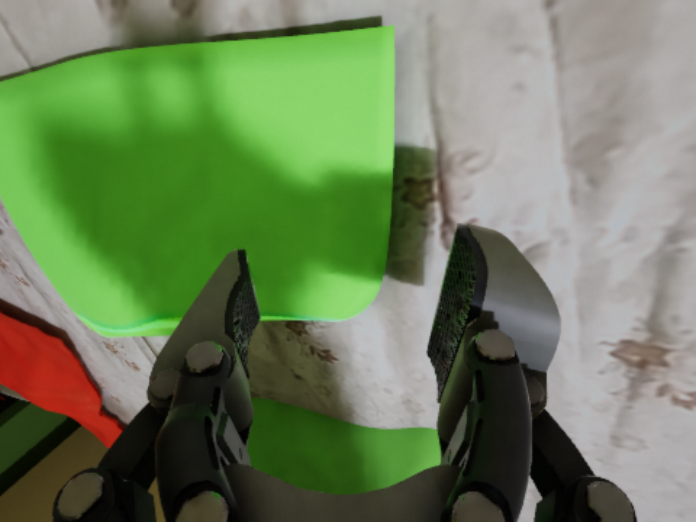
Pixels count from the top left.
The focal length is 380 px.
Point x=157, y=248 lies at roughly 7.9 in from the camera.
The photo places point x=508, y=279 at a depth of 3.4 in.
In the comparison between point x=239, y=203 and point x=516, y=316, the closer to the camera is point x=516, y=316.
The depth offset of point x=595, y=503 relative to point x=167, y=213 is -4.5 in.
